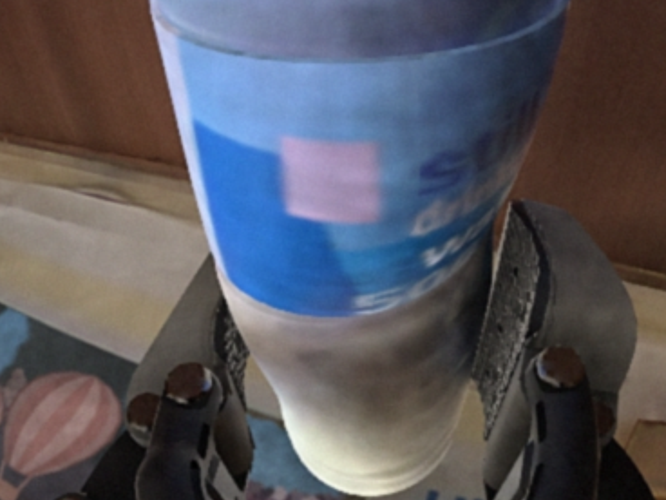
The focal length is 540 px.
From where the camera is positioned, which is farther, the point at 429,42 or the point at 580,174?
the point at 580,174

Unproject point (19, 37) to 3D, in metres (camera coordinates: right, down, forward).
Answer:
(-0.182, -0.121, 0.259)

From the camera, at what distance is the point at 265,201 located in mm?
62

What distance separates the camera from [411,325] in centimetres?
9.9

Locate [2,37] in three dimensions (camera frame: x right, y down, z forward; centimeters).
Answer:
(-19.7, -12.5, 26.3)

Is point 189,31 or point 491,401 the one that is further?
point 491,401

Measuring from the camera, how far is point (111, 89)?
0.882 ft

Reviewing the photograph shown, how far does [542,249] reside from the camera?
0.288ft

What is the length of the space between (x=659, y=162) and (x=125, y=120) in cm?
27.0

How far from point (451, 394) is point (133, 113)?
23.1 centimetres

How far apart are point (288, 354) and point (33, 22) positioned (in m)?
0.258

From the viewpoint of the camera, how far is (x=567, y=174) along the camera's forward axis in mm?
215

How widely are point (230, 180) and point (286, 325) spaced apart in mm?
32

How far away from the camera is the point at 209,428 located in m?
0.082

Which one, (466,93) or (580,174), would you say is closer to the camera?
(466,93)

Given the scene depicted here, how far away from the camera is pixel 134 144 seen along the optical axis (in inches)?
11.69

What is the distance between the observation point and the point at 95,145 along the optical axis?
0.311 m
